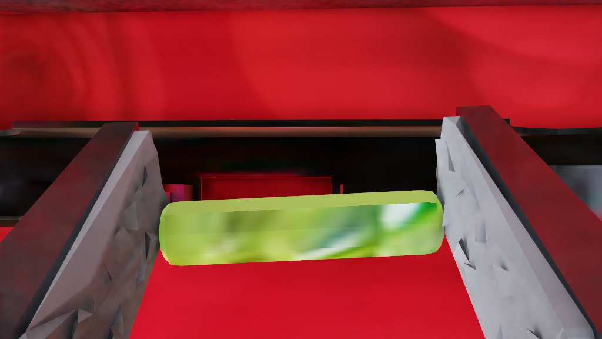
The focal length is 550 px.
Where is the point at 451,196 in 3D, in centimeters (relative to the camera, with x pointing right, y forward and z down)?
(1.9, 6.9, 0.3)

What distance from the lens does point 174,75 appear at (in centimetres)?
14.8

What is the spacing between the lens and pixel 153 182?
7.2cm

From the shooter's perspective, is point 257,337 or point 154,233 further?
point 257,337

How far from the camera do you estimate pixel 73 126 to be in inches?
4.86

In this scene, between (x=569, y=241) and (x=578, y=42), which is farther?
(x=578, y=42)

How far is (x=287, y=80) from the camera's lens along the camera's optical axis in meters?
0.148

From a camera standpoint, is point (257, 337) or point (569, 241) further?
point (257, 337)

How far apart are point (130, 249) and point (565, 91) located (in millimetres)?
126

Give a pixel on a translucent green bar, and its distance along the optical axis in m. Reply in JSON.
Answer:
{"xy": [221, 232], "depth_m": 0.072}

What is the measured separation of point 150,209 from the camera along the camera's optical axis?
0.070m

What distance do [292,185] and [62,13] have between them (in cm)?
7.8

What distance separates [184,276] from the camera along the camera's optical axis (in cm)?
14.6

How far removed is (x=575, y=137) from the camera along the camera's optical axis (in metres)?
0.143

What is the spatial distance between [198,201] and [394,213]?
0.087ft

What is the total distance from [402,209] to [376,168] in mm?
72

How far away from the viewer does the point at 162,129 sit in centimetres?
12.7

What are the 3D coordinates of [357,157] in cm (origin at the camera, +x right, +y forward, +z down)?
(1.5, 14.4, -0.3)
